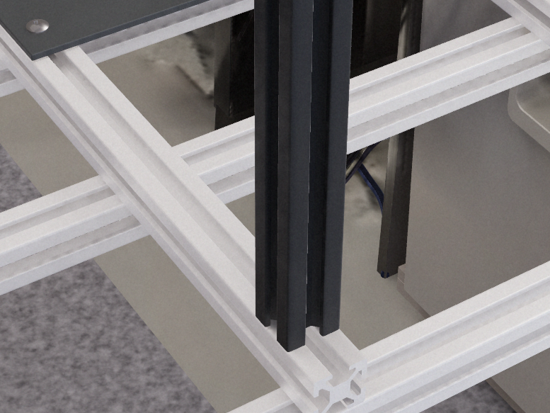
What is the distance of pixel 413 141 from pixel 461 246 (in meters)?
0.087

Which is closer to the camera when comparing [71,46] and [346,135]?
[346,135]

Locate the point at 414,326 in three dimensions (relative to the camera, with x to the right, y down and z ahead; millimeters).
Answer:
(47, 40, 565)

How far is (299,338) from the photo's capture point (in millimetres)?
527

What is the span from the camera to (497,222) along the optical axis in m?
1.203

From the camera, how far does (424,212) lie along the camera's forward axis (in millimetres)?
1292

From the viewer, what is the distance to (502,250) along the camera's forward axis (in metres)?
1.211

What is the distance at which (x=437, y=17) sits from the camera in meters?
1.176

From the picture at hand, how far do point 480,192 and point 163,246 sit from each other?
64.7 centimetres

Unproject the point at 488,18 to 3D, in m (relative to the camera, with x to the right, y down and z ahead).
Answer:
(0.143, -0.126, 1.121)

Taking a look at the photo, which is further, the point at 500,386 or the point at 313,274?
the point at 500,386

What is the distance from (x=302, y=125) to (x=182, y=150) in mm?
169

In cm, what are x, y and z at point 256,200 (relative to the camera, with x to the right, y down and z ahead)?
(-0.6, -0.2, 50.7)

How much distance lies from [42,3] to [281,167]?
21.7 centimetres

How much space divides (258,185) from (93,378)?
2.810ft

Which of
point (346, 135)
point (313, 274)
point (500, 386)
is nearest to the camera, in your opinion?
point (346, 135)

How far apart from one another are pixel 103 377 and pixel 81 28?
714 millimetres

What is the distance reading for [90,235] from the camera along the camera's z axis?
0.618 metres

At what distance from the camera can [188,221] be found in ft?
1.883

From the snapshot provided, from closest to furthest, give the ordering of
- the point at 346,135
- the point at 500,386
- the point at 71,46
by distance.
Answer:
the point at 346,135 < the point at 71,46 < the point at 500,386

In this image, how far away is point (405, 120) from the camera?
0.671 m

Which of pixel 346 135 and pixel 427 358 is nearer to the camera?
pixel 346 135

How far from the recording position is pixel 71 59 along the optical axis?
2.111 feet
